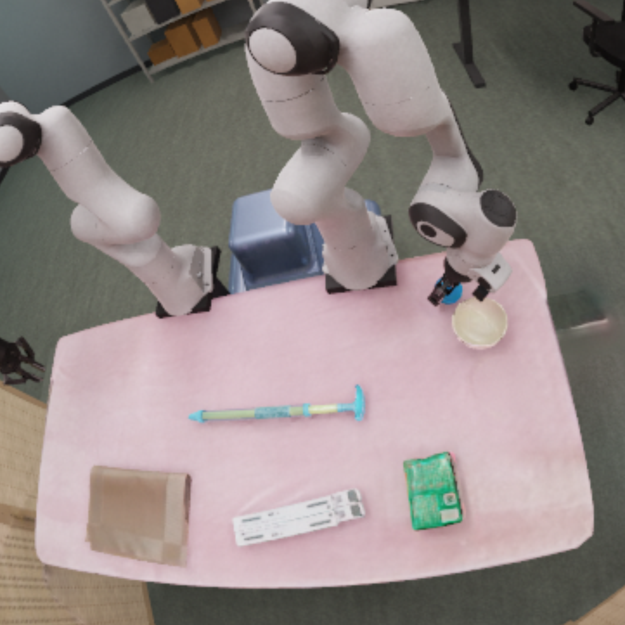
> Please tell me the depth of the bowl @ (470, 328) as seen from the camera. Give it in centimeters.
93.7 cm
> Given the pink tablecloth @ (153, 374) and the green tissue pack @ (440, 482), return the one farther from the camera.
the pink tablecloth
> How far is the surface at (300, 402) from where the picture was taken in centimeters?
98.7 cm
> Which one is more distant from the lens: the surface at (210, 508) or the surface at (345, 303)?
the surface at (345, 303)
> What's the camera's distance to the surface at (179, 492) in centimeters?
94.2 cm
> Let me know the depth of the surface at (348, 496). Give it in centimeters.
84.3 cm
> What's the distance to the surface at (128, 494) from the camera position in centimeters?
97.9 cm
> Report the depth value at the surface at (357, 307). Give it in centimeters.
106.0 cm
